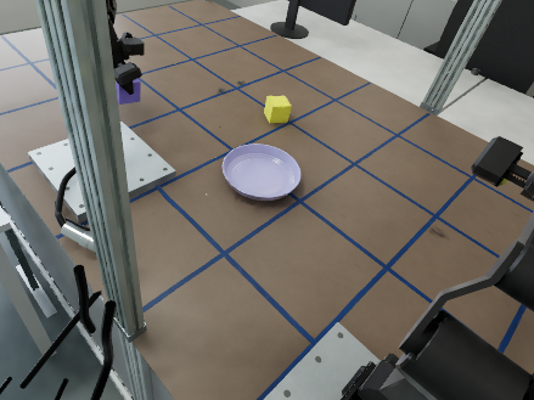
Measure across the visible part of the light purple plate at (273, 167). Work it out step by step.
True size ~ 19.6 cm
Edges: (222, 172), (300, 172)
Size in the image = 300 - 222 = 78 px
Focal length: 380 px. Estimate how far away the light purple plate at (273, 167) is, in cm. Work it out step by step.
Distance = focal length * true size / size in the image = 380 * 19.6 / 78 = 95.5 cm
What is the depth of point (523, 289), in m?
0.260
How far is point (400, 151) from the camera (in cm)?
113.0
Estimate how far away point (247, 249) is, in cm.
79.9
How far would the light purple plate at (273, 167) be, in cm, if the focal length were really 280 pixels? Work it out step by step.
Distance = focal length * true size / size in the image = 280 * 19.6 / 78 = 70.4 cm
